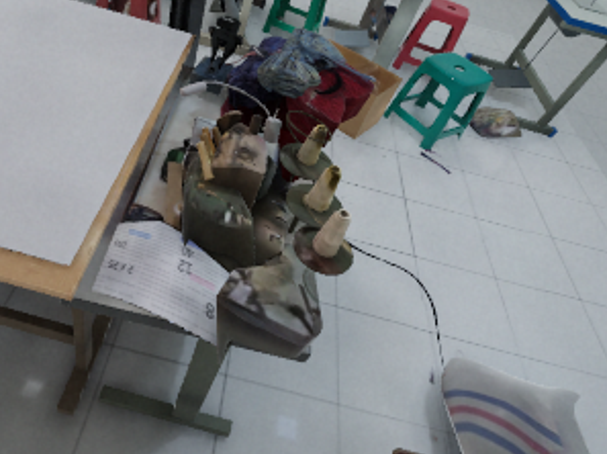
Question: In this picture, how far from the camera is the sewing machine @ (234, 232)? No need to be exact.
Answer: I'd say 0.9 meters.

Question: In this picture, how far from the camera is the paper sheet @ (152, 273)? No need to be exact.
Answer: I'd say 0.8 meters.

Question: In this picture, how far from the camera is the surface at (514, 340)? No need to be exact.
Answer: I'd say 2.1 meters.

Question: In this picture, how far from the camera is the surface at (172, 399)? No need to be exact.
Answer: I'd say 1.4 meters.

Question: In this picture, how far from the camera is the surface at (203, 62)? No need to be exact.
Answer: I'd say 1.3 meters.

